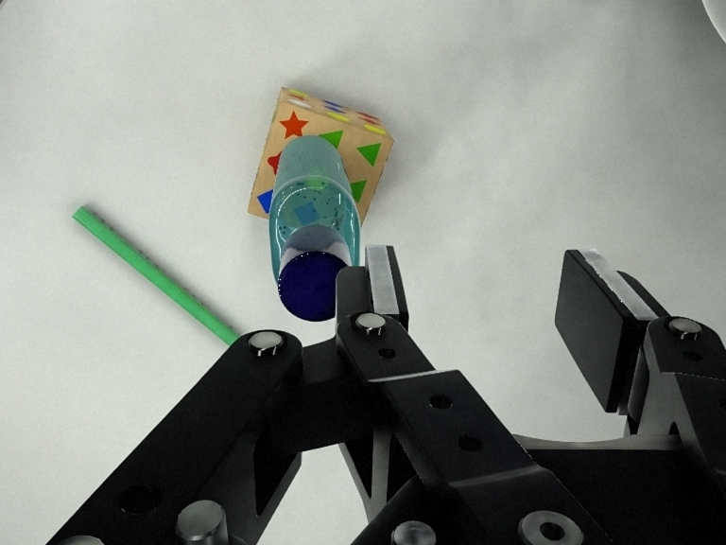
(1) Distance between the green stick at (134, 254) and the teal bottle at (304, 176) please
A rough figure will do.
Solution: Roughly 17 cm.
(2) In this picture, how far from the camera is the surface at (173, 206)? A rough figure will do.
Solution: Close to 36 cm.
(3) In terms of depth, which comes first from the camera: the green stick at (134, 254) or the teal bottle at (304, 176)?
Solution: Closer: the teal bottle
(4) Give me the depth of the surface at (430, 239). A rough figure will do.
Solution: Roughly 38 cm.
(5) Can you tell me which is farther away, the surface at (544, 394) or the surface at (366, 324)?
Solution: My answer is the surface at (544, 394).
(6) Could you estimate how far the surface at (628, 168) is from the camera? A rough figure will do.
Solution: Roughly 37 cm from the viewpoint.
